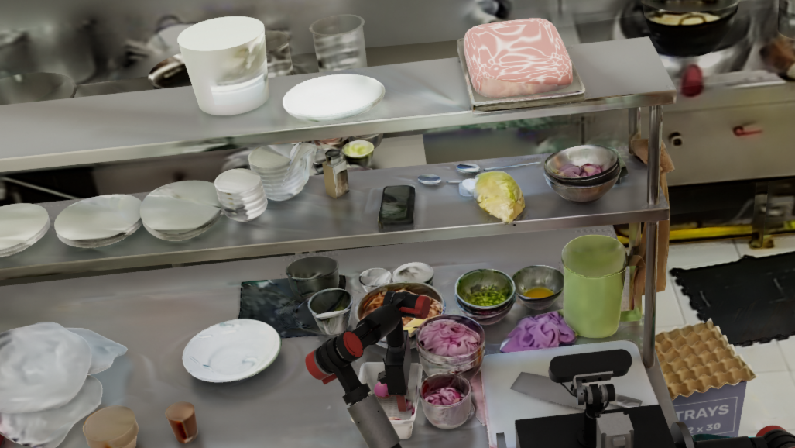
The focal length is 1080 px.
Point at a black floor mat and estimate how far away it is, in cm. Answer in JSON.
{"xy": [734, 311], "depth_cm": 414.6}
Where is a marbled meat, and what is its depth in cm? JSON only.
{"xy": [515, 52], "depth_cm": 232.6}
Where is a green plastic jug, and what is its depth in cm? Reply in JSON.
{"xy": [590, 258], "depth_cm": 282.8}
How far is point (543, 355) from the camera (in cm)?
272.8
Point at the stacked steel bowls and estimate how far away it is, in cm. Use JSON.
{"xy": [577, 195], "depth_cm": 239.4}
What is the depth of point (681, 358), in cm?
340.7
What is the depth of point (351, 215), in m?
2.539
